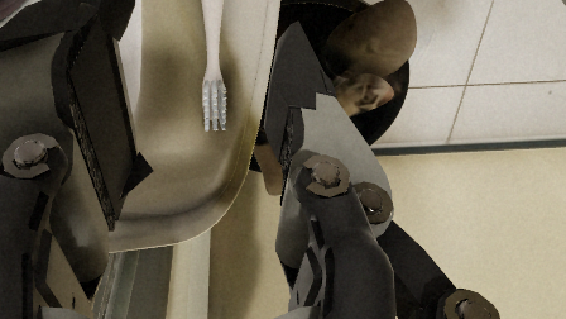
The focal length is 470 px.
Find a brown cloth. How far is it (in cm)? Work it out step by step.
Position in the image: (358, 39)
Edge pixels: (327, 66), (415, 22)
Span in pixels = √((415 - 327)² + (66 - 22)²) = 98 px
Actual span ≈ 14.5 cm
Depth = focal length · actual span / span in pixels = 470 · 14.5 / 98 = 69.5 cm
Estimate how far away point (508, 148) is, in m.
1.418
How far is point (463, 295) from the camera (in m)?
0.078
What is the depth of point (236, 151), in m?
0.287
